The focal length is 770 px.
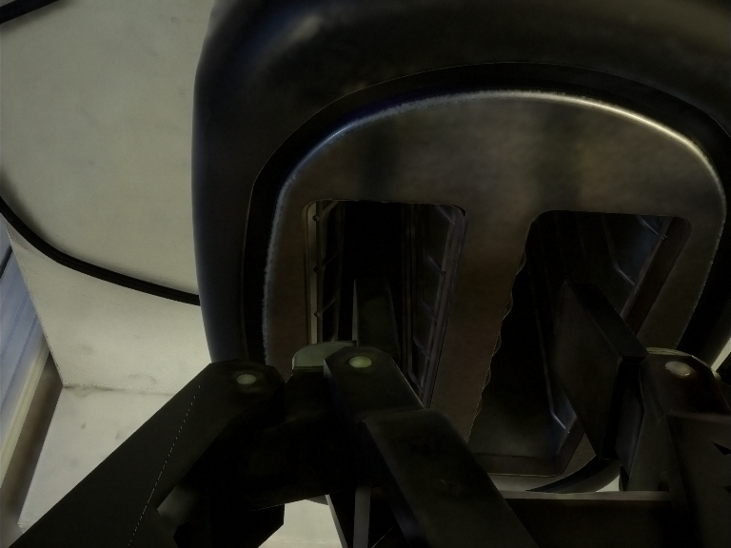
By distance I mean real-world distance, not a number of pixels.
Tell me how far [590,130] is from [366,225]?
20.1cm

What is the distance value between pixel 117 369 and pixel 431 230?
38.0cm

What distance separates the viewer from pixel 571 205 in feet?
0.56

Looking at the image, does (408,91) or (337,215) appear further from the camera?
(337,215)

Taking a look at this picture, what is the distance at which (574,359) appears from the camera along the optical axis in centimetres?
16.1

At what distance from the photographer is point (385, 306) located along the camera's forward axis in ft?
0.50

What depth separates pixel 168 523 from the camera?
9.5 cm

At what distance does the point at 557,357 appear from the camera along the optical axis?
173 millimetres

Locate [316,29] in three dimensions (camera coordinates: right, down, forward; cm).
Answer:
(-0.9, -4.6, 14.4)

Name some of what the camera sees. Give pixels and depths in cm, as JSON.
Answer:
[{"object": "toaster power cord", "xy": [173, 295], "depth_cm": 49.9}]

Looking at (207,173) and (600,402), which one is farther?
(207,173)

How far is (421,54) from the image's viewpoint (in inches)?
5.69

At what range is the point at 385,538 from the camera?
0.09 m

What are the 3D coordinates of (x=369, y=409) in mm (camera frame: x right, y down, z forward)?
(1, 20, 112)

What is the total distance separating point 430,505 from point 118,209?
0.40m

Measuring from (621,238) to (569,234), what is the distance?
5.4 centimetres

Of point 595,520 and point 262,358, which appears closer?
point 595,520

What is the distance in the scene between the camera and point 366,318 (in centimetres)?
14.8
